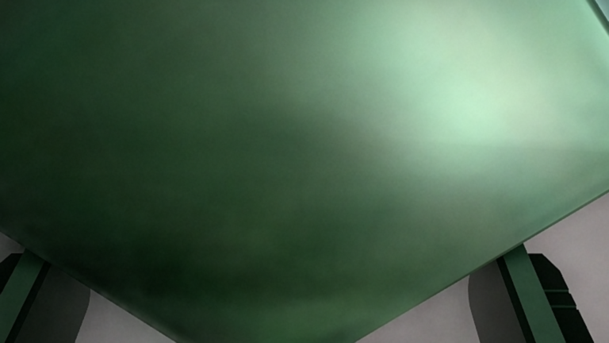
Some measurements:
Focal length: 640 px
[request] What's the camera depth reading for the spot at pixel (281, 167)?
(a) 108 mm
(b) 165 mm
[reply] (a) 108 mm
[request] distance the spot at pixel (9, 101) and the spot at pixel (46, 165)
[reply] 13 mm
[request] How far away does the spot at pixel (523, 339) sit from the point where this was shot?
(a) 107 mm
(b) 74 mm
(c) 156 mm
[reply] (a) 107 mm
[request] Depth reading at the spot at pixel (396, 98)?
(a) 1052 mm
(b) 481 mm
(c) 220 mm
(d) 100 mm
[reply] (d) 100 mm
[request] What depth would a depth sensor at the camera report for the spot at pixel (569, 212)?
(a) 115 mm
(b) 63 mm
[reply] (a) 115 mm
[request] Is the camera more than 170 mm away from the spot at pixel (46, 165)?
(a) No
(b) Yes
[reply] (a) No
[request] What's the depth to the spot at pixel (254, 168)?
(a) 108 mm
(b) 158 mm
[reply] (a) 108 mm
